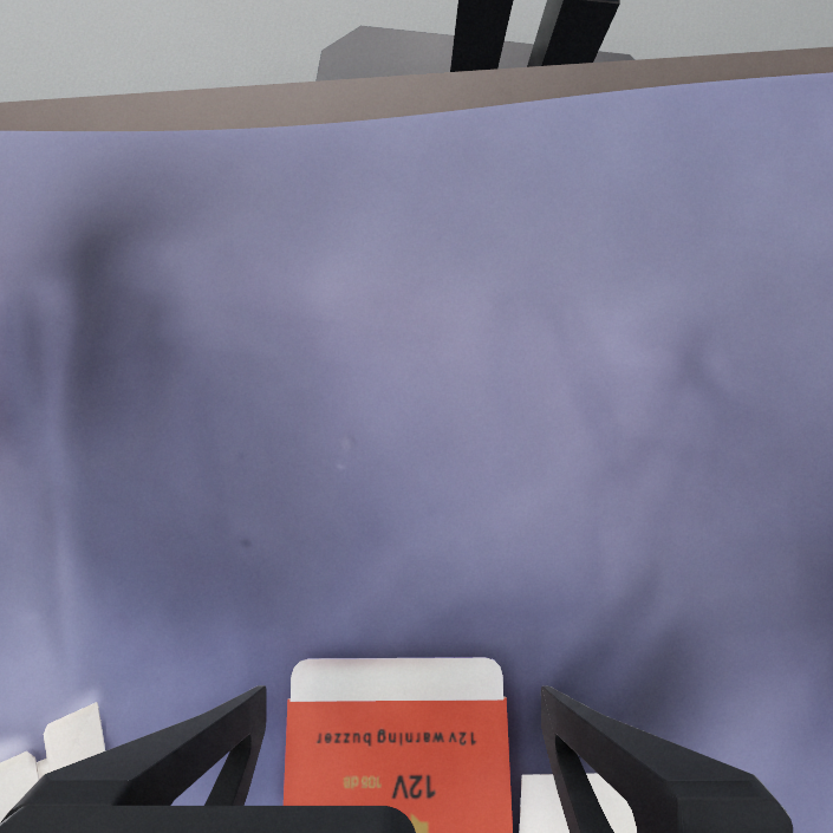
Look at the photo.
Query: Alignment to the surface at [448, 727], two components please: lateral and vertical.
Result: 1.6 cm right / 1.6 cm down
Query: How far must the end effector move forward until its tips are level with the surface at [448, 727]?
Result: Approximately 1.3 cm
